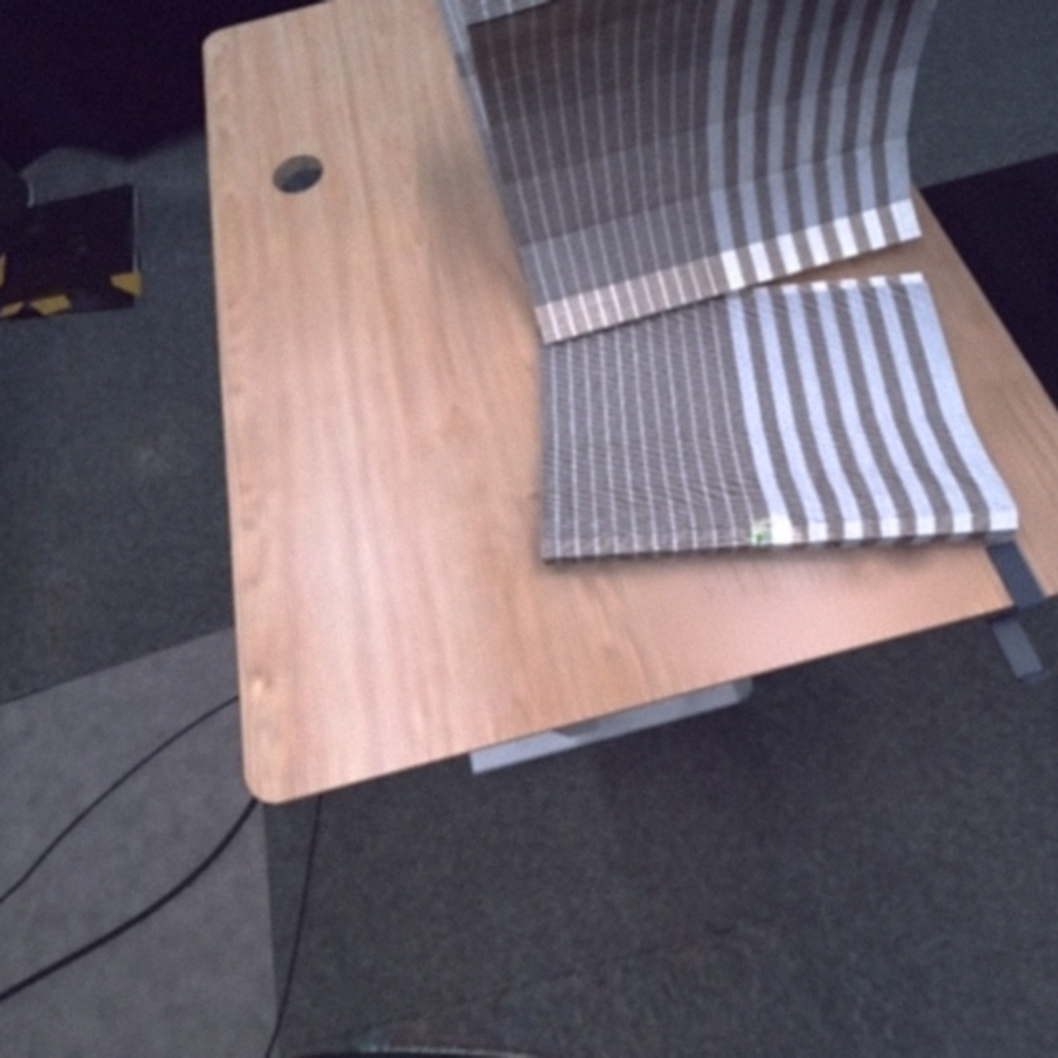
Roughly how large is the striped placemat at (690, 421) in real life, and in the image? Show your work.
Actual size ≈ 30.3 cm
Edge pixels: (540, 431), (963, 405)
Apparent size = sqrt((963 - 540)^2 + (431 - 405)^2) = 424 px
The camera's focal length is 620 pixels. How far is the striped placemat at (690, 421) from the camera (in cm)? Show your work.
Distance from the camera = focal length * actual size / apparent size = 620 * 30.3 / 424 = 44.3 cm
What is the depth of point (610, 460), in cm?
44.4
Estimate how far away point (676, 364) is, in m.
0.47
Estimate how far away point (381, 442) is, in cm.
47.7
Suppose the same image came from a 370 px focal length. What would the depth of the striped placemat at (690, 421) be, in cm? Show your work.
Distance from the camera = focal length * actual size / apparent size = 370 * 30.3 / 424 = 26.4 cm
